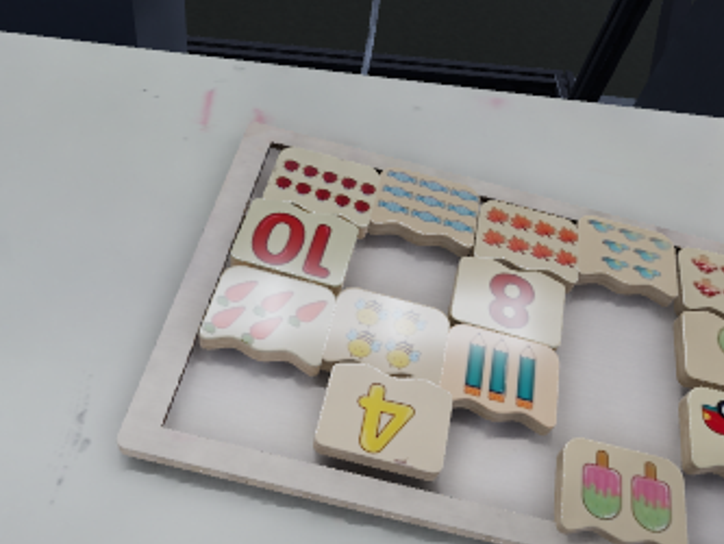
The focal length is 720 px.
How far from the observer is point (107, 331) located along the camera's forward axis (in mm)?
208

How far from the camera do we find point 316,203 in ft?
0.783

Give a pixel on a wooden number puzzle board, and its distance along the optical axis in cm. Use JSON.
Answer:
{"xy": [603, 347], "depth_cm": 23.0}

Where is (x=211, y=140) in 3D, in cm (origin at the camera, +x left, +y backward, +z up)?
(5.3, -26.1, 4.5)

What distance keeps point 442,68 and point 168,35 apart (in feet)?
3.076

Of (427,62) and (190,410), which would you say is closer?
(190,410)

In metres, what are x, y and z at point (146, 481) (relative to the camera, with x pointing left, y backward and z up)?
(0.056, -0.182, -0.055)

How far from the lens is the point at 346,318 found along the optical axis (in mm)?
212

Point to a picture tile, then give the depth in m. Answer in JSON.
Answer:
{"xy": [253, 323], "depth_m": 0.206}

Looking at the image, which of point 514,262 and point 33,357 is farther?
point 514,262

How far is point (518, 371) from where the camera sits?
0.691 feet

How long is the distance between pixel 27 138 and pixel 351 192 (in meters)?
0.110

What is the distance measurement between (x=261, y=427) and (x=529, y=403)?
0.252 ft

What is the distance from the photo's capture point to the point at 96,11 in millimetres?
394

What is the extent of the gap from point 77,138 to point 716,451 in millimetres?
228

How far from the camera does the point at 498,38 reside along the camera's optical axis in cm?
168.4

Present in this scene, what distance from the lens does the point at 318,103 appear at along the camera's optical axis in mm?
282

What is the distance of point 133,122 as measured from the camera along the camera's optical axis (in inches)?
10.25
